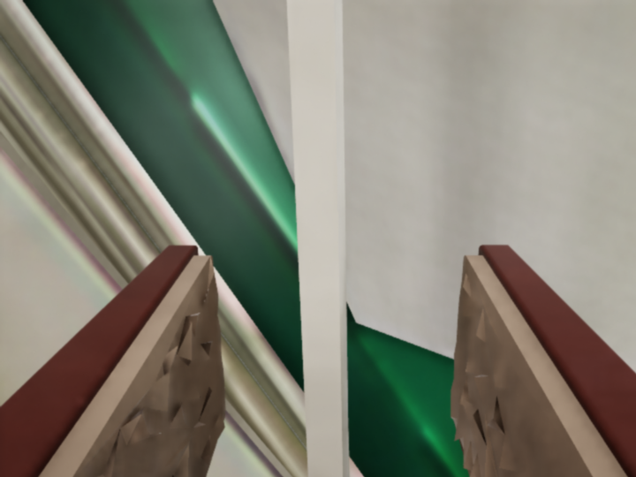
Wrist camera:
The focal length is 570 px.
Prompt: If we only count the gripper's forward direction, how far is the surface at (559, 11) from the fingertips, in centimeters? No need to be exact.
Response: 12

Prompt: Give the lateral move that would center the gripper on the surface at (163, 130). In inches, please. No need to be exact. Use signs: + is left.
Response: 2

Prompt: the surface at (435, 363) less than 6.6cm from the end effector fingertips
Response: No.

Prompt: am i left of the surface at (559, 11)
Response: Yes.

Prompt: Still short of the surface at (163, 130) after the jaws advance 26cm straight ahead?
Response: No.

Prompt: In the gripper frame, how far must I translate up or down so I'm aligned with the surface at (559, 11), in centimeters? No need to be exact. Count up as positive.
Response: 4

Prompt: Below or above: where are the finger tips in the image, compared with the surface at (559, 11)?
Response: Below.

